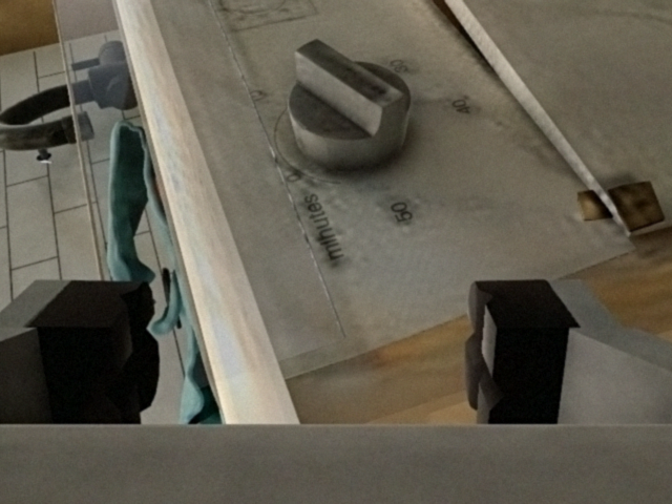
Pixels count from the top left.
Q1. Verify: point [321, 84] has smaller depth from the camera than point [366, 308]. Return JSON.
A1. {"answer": false}

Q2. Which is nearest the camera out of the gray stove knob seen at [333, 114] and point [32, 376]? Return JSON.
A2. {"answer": "point [32, 376]"}

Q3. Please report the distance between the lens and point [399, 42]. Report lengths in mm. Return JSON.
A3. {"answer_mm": 263}

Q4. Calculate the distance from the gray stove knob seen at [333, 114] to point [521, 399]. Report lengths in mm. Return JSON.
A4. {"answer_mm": 149}

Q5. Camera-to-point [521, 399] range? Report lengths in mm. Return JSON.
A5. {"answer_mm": 82}

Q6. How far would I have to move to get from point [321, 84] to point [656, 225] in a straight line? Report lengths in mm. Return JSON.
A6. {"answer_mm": 109}

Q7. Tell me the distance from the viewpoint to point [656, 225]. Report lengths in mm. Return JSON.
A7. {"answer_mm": 198}

